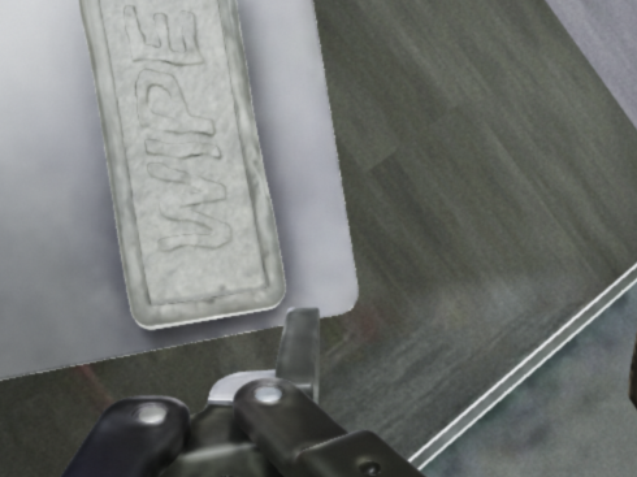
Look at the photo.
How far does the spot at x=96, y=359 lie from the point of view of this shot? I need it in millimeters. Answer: 247 millimeters
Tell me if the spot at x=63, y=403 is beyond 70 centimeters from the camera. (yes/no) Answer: yes
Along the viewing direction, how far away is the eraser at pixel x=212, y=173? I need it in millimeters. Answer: 231 millimeters
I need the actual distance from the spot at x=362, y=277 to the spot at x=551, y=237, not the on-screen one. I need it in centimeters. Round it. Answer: 38 centimeters
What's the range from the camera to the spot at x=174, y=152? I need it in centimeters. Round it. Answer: 23 centimeters
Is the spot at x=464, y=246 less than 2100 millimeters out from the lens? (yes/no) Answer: yes
